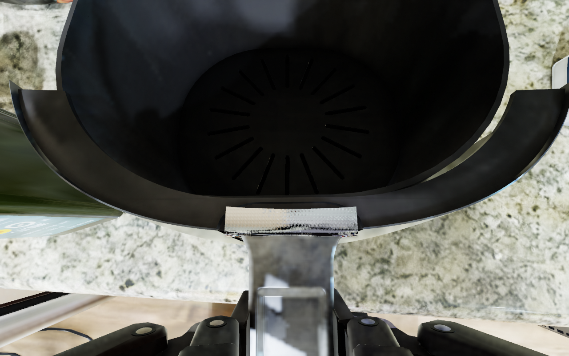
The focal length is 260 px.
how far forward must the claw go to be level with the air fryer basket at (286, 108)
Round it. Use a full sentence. For the fingertips to be even with the air fryer basket at (286, 108), the arm must advance 11 cm.
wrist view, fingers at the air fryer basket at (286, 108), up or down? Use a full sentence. In this camera frame, the fingers aim at the air fryer basket at (286, 108) once they move up.
